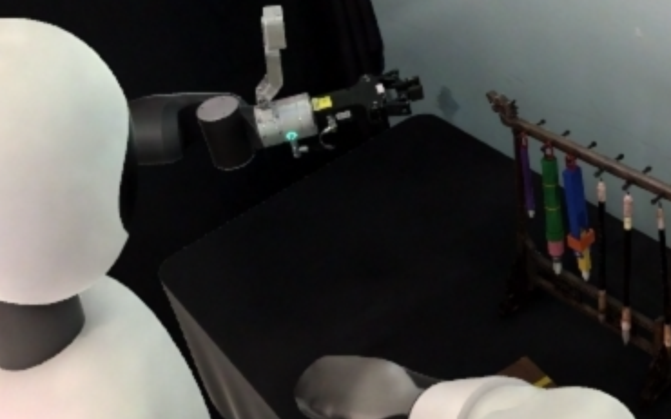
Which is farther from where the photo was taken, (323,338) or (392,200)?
(392,200)

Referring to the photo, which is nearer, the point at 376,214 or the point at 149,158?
the point at 149,158

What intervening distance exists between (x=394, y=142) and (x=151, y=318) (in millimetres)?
1037

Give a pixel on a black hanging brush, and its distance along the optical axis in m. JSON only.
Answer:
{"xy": [628, 320], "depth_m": 1.168}

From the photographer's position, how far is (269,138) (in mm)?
1176

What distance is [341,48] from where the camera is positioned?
6.093 feet

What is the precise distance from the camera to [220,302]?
1.53 meters

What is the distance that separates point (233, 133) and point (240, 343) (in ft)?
1.37

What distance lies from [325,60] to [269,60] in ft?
2.46

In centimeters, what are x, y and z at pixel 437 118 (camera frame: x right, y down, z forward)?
(20.8, -18.4, 181.2)

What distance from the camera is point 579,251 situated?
1.17 m

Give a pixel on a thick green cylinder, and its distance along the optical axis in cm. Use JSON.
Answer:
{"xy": [550, 196], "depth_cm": 115.6}

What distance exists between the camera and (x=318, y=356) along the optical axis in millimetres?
1383

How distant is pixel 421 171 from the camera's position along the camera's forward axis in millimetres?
1690

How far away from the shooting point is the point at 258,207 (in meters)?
1.71

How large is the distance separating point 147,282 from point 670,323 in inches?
44.58

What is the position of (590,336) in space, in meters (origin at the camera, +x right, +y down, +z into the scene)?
(0.375, 0.187, 1.301)

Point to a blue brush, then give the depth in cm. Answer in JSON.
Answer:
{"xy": [573, 175], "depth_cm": 109.0}

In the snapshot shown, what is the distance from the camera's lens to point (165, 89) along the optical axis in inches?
67.48

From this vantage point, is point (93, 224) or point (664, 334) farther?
point (664, 334)
